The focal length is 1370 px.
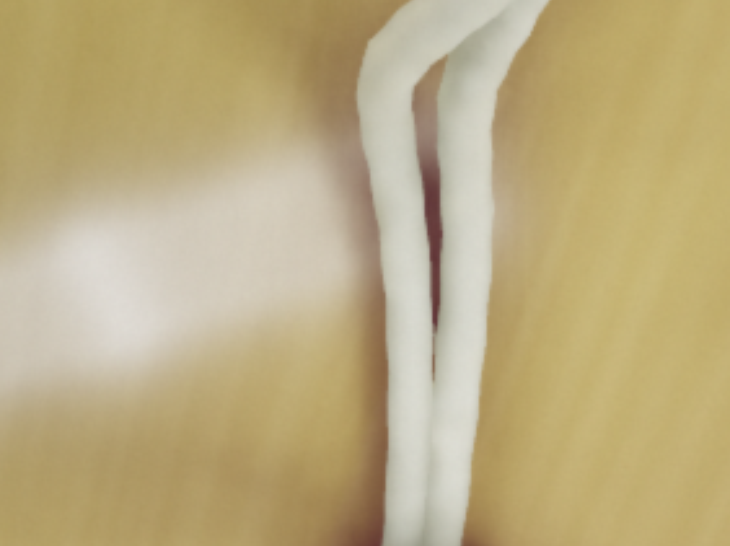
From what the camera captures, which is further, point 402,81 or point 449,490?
point 449,490

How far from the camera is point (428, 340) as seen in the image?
0.321 feet

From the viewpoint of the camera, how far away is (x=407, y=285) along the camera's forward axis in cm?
9.5

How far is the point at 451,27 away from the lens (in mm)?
68

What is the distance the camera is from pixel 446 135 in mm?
85

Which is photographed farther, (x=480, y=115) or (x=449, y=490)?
(x=449, y=490)

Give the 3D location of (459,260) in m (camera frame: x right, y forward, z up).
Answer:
(0.006, 0.093, 0.001)

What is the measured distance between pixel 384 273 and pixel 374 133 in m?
0.013

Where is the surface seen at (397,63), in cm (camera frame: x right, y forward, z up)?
(0.2, 7.4, 1.1)

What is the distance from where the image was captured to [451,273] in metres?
0.094

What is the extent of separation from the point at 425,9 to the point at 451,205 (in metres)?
0.024

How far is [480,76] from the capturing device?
0.079m

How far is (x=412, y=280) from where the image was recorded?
0.095m

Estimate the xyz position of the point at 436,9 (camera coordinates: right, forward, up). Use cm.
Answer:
(0.4, 6.7, 1.3)

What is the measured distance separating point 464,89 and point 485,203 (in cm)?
1.2

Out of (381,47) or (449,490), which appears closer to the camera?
(381,47)

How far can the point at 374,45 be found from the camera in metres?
0.076

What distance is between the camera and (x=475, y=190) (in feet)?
0.291
